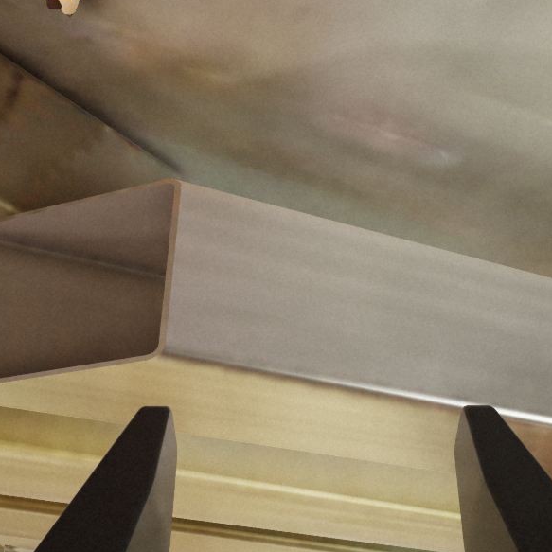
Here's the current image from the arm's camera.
**Question:** Depth of the point at (346, 347) from the viewer? Give it in millimetres.
**Answer:** 188

**Question:** Depth of the point at (544, 66) from the viewer? Give it in millimetres.
**Answer:** 220

**Question:** Depth of the point at (72, 353) from the viewer? Give it in millimetres.
**Answer:** 210

**Question:** Depth of the point at (68, 438) from the viewer? Give it in millimetres.
**Answer:** 231

**Question:** Depth of the point at (290, 235) from the viewer? Give it in millimetres.
**Answer:** 197

**Question:** Depth of the point at (283, 68) from the viewer? Give it in millimetres.
**Answer:** 225

**Question:** What's the distance between the point at (72, 353) and the point at (290, 235)? Give it in millimetres.
**Answer:** 65

